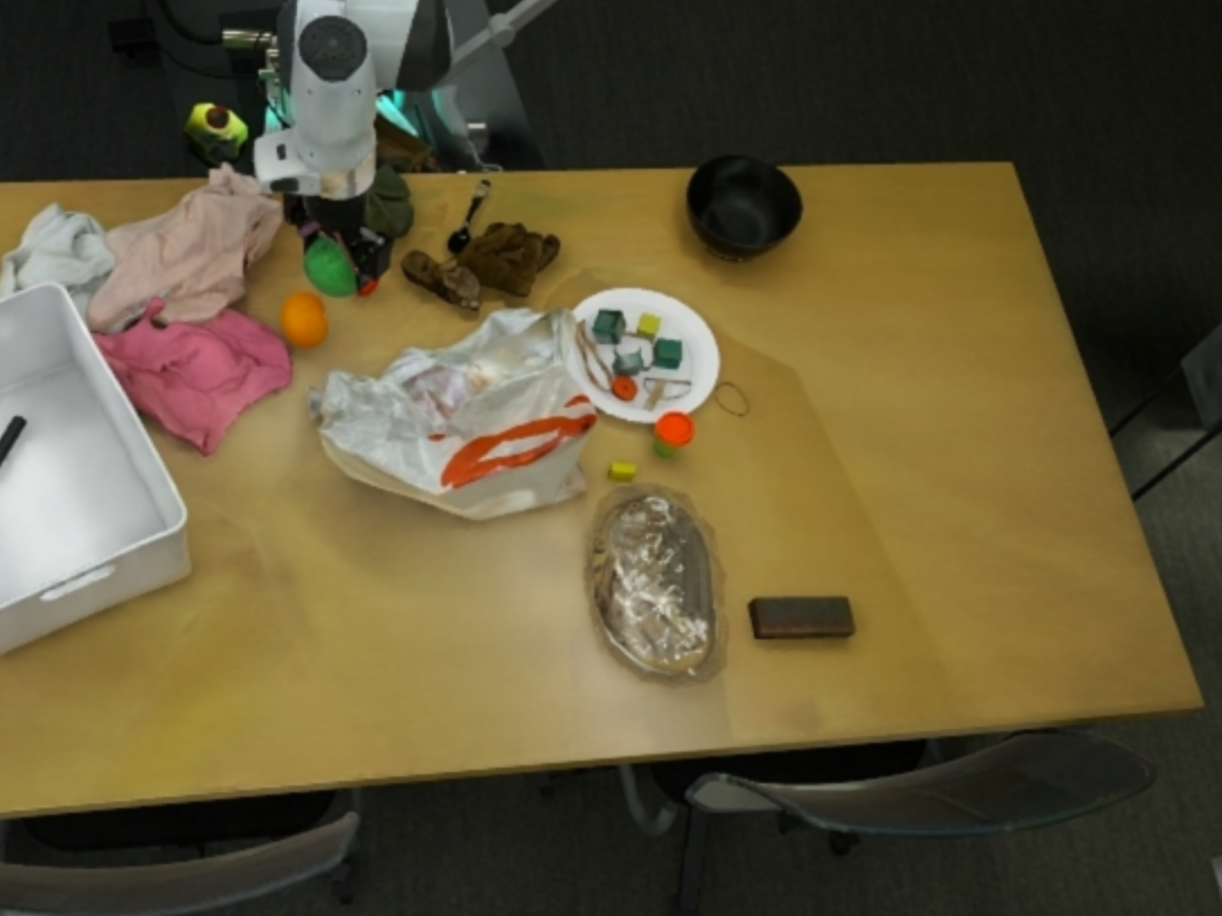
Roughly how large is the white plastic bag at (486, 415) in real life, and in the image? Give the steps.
Actual size ≈ 33.7 cm
Edge pixels: (326, 453), (584, 393)
Apparent size = √((584 - 326)² + (453 - 393)²) = 265 px
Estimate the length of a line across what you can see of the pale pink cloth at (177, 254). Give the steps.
Actual size ≈ 16.6 cm
Edge pixels: (155, 216), (215, 316)
Apparent size = √((215 - 155)² + (316 - 216)²) = 117 px
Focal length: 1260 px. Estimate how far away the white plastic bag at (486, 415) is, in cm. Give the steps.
Depth = focal length · actual size / apparent size = 1260 · 33.7 / 265 = 160.2 cm
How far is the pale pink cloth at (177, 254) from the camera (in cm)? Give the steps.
Depth = focal length · actual size / apparent size = 1260 · 16.6 / 117 = 178.8 cm
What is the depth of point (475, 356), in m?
1.75
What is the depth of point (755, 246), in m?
1.80
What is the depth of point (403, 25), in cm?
130.2
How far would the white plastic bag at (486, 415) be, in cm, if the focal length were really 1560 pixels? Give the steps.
Depth = focal length · actual size / apparent size = 1560 · 33.7 / 265 = 198.4 cm
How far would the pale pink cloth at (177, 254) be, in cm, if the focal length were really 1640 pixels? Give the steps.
Depth = focal length · actual size / apparent size = 1640 · 16.6 / 117 = 232.7 cm
